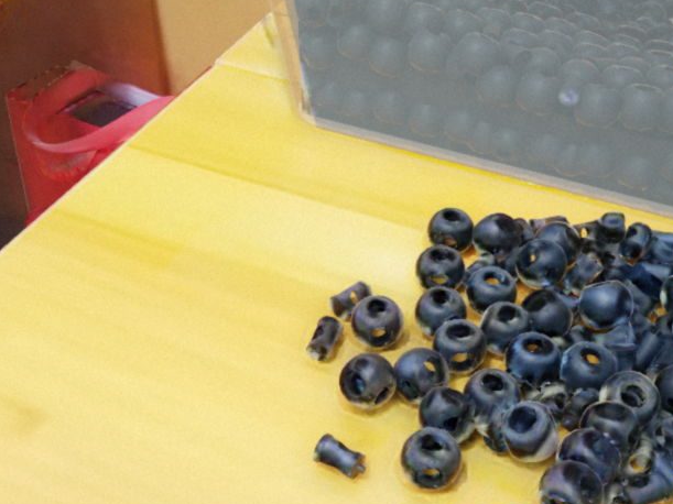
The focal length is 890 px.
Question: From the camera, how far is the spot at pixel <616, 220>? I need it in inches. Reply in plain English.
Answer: The spot at pixel <616, 220> has a depth from the camera of 13.0 inches.

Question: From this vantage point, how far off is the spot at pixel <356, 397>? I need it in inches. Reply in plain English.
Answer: Along the camera's viewing axis, the spot at pixel <356, 397> is 10.9 inches out.

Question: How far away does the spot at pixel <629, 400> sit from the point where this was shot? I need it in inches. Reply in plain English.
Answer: From the lens, the spot at pixel <629, 400> is about 11.0 inches away.

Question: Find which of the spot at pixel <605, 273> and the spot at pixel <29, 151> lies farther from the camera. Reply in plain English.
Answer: Depth comparison of the spot at pixel <605, 273> and the spot at pixel <29, 151>: the farther is the spot at pixel <29, 151>.

